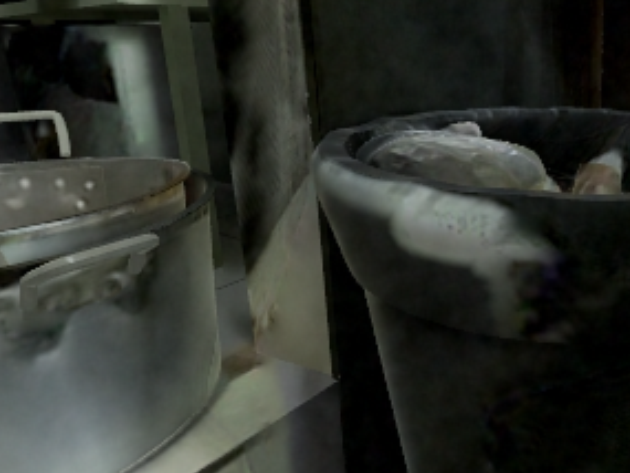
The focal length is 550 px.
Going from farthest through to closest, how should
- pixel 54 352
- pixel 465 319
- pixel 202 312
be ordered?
pixel 202 312, pixel 54 352, pixel 465 319

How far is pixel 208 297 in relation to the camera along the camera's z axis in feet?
2.49

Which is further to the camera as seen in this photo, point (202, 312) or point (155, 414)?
point (202, 312)

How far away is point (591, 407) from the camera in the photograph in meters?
0.41

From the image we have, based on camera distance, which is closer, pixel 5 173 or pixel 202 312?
pixel 202 312

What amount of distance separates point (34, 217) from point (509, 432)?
2.534 feet

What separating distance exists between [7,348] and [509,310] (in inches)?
17.11

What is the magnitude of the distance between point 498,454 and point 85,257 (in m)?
0.38

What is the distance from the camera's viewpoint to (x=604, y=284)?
34.1cm

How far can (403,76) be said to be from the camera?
0.72 m

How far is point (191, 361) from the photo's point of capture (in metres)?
0.72

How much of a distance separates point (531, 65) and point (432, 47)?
11.77 inches

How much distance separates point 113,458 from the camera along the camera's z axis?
2.157ft

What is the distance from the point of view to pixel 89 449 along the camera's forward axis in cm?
64.0

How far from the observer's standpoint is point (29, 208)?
954 millimetres

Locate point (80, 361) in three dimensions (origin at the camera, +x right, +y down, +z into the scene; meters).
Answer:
(-0.196, 0.112, 0.610)

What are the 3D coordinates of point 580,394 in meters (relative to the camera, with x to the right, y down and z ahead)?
(0.215, 0.127, 0.407)
